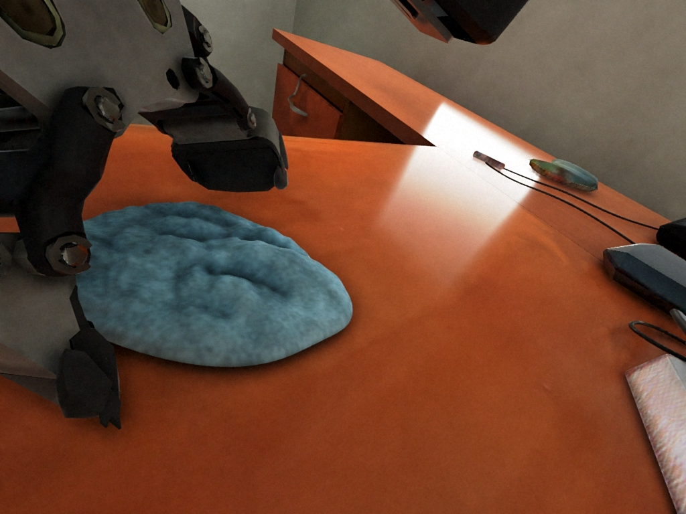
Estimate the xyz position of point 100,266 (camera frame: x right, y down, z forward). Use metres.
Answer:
(-0.099, 0.004, 0.107)

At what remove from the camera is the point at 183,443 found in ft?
0.294

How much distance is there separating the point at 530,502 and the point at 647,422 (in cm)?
11.0

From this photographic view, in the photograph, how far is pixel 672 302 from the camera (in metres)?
0.252

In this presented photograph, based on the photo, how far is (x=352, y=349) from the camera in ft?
0.439

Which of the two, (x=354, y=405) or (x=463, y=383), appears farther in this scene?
(x=463, y=383)

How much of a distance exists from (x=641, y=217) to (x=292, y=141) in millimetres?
728

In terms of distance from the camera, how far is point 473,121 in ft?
2.545

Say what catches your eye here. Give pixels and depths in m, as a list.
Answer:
- green-grey cloth (581, 179): 0.530 m
- light blue cloth (234, 285): 0.110 m
- black router (655, 278): 0.264 m
- black cable (664, 348): 0.174 m

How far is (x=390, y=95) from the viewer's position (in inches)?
26.41

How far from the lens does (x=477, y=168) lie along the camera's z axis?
17.09 inches

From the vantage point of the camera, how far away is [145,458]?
0.277ft

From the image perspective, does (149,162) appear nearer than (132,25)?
No

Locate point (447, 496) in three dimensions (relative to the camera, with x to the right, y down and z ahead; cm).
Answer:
(4.1, 9.3, 10.2)

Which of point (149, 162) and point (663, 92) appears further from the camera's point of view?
point (663, 92)

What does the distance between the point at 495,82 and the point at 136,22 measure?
117.2 cm

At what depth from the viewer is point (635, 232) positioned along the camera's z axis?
1.473 feet

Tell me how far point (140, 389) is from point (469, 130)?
770 mm
